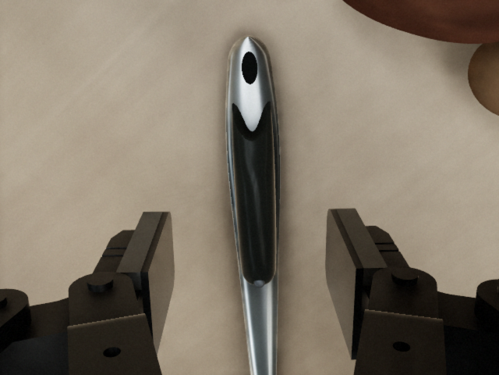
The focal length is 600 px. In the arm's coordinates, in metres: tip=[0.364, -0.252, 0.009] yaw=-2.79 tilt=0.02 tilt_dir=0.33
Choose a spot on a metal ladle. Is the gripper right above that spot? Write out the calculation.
Metal ladle: pixel (256, 226)
Going straight down, the gripper lands at: (249, 174)
Gap right in the picture ≈ 0.002 m
Gap up in the picture ≈ -0.020 m
Picture right, in the arm's axes = (cos(yaw), sin(yaw)) = (cos(-2.79), sin(-2.79)) = (-0.939, -0.344)
Picture up, in the arm's axes = (-sin(yaw), cos(yaw)) = (0.344, -0.939)
Move = gap right · picture right + gap up · picture up = 0.002 · (-0.939, -0.344) + (-0.020) · (0.344, -0.939) = (-0.009, 0.018) m
Target = tip + move = (0.364, -0.252) + (-0.009, 0.018) = (0.355, -0.234) m
Distance to move = √((-0.009)² + 0.018²) = 0.02012 m
Lined up (within 0.02 m)? 0.02012 ≥ 0.02, so no
